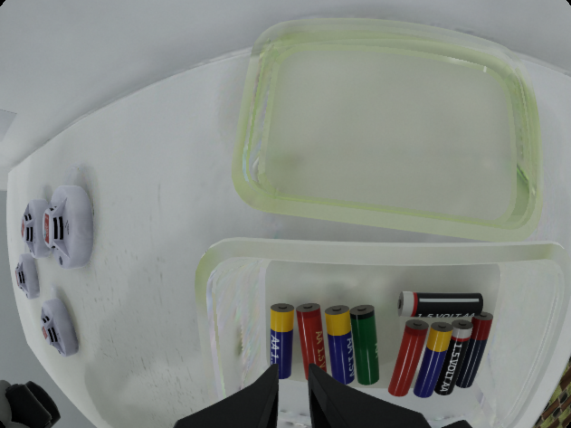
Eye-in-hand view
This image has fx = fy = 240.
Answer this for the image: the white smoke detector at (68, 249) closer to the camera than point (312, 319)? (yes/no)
no
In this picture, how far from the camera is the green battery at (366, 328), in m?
0.112 m
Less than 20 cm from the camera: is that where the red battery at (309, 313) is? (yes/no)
yes
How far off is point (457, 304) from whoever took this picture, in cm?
9.8 cm
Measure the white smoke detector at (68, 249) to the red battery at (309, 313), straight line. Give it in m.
0.246 m
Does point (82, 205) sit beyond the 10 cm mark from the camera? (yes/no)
yes
